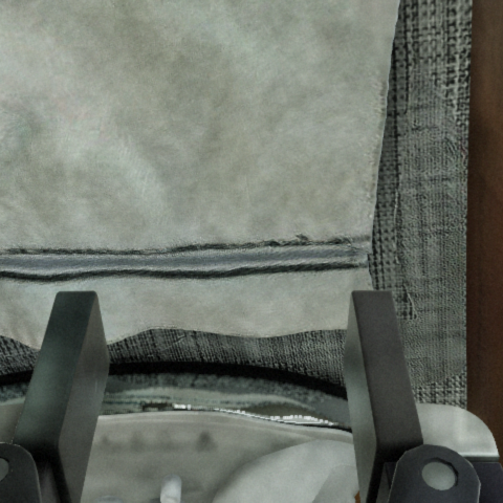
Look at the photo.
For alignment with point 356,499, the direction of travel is right.
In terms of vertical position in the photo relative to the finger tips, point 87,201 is further up.
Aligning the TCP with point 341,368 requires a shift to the right.
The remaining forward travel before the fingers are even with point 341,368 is 139 mm.
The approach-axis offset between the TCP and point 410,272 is 136 mm.
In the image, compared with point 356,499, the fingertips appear higher.
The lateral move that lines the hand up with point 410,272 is 74 mm to the right.
